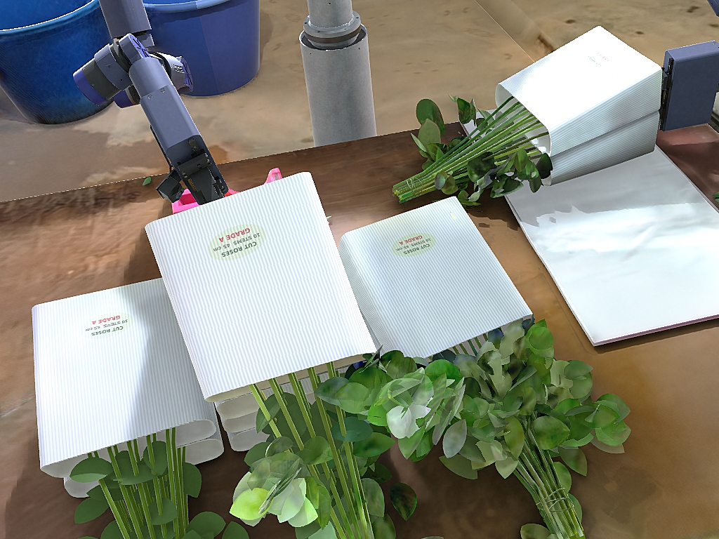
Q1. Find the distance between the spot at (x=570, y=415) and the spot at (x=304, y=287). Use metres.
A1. The distance is about 0.361 metres.

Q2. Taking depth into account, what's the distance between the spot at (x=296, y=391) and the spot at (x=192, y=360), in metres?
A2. 0.113 metres or so.

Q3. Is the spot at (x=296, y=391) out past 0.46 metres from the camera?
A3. yes

